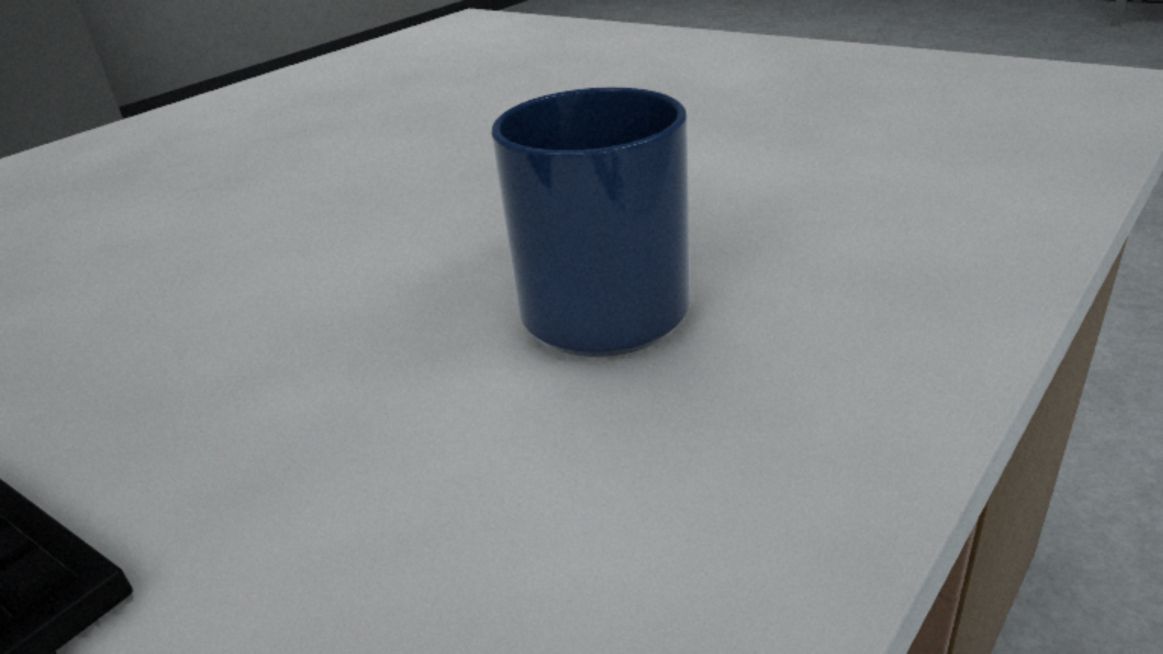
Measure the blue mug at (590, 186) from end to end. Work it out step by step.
Physical size ≈ 12.1 cm
Edges: (588, 88), (594, 357)
Size in the image = √((594 - 588)² + (357 - 88)²) = 269 px
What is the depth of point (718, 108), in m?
0.623
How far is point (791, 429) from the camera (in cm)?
31.1
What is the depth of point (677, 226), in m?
0.342
